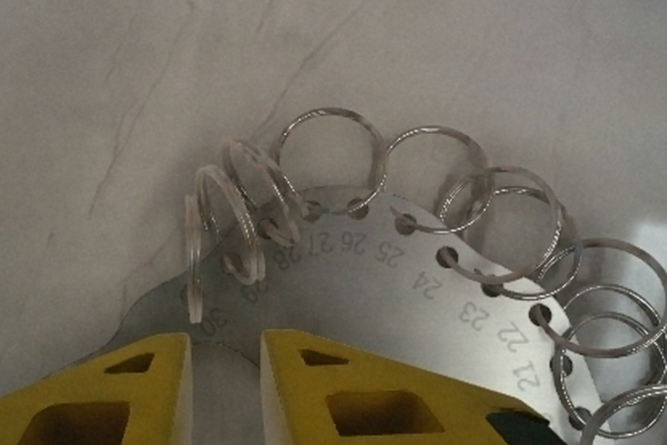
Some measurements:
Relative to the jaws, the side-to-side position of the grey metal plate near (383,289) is 30 mm to the right.
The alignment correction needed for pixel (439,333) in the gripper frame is 39 mm to the right and 13 mm down.
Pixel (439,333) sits 44 mm from the gripper's fingertips.
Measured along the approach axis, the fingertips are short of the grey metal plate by 23 mm.
